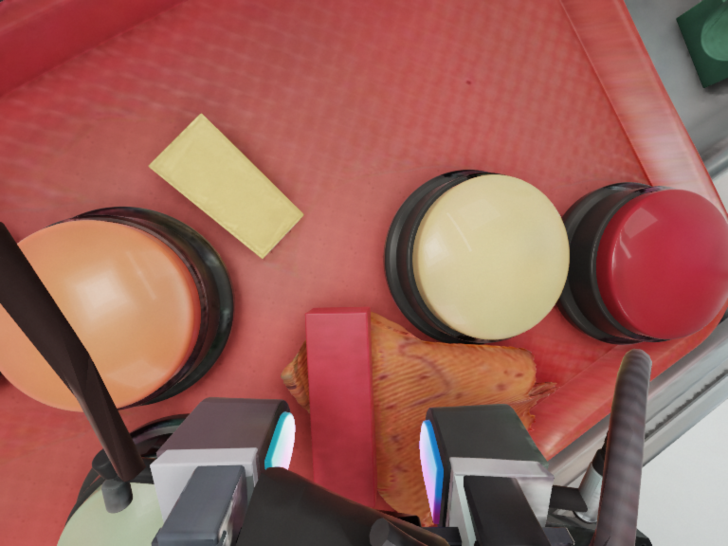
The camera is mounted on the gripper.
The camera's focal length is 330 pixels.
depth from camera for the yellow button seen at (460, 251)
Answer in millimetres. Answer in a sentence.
The depth of the yellow button seen at (460, 251) is 133 millimetres.
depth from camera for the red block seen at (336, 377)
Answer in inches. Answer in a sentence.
From where the picture was taken, the red block seen at (336, 377) is about 5.9 inches away.
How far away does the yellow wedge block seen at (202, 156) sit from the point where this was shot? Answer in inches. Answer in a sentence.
Relative to the camera, the yellow wedge block seen at (202, 156) sits at a depth of 5.4 inches.
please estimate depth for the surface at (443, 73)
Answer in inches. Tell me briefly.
The depth of the surface at (443, 73) is 6.7 inches.
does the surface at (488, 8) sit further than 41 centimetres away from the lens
no
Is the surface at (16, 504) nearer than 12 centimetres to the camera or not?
no
